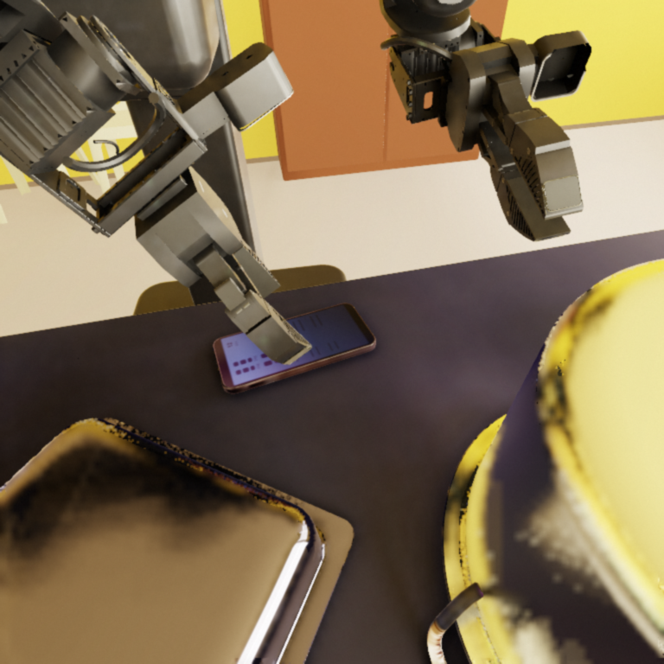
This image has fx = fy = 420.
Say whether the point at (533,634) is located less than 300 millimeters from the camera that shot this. yes
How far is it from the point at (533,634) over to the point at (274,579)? 137 millimeters
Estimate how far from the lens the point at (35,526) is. 272 millimeters
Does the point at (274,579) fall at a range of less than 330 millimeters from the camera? yes
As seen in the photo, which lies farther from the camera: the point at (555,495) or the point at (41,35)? the point at (41,35)
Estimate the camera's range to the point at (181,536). 264 millimeters
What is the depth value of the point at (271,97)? 282 millimeters
